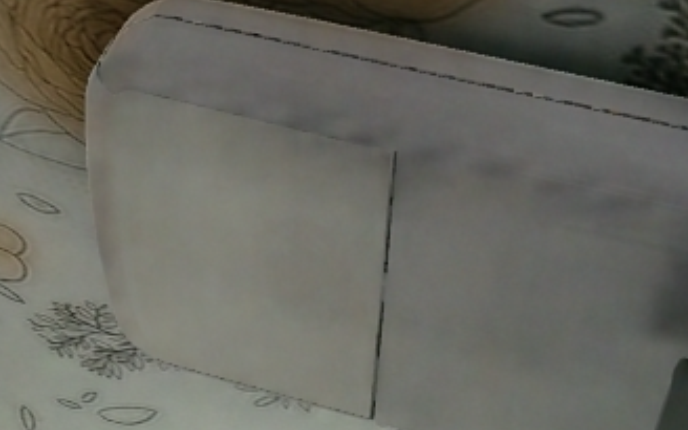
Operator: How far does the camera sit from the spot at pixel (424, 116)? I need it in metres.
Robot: 0.149 m
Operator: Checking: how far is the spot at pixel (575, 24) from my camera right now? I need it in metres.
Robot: 0.155 m
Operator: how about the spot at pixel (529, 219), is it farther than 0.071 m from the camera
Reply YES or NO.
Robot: YES
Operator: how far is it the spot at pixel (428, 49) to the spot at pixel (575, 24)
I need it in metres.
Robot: 0.016 m
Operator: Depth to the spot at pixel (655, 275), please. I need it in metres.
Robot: 0.152 m
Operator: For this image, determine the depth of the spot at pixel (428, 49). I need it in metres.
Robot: 0.156 m
